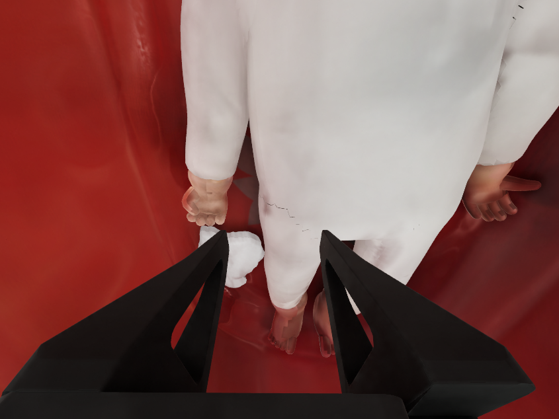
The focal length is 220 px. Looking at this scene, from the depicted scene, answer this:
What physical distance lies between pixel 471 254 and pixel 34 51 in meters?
0.389

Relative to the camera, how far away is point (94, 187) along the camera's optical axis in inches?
7.17

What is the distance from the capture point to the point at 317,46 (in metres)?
0.106

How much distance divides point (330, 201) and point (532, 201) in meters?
0.180

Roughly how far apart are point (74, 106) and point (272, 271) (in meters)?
0.203

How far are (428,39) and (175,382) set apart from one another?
15.8cm

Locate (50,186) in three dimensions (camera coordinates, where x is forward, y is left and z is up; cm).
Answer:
(15.7, 16.9, 1.6)

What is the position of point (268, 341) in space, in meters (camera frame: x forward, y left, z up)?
(0.309, 0.018, -0.192)

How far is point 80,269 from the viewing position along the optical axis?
0.178 metres

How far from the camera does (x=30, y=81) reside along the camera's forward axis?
0.140m

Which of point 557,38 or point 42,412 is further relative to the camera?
point 557,38

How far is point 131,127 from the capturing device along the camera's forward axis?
0.646 ft

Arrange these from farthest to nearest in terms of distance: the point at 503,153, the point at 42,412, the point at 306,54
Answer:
the point at 503,153, the point at 306,54, the point at 42,412

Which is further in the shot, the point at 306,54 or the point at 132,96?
the point at 132,96

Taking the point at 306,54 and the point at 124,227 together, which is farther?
the point at 124,227

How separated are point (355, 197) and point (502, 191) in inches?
5.54

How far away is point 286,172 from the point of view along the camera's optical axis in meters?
0.138

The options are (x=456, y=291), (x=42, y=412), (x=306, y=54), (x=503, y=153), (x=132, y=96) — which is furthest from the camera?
(x=456, y=291)

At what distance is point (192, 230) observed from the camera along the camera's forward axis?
0.888ft

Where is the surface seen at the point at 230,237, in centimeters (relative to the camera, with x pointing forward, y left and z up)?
(25.5, 5.9, -3.4)

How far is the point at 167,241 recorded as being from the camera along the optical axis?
0.831 feet

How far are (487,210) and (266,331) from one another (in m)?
0.294

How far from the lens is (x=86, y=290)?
183 millimetres
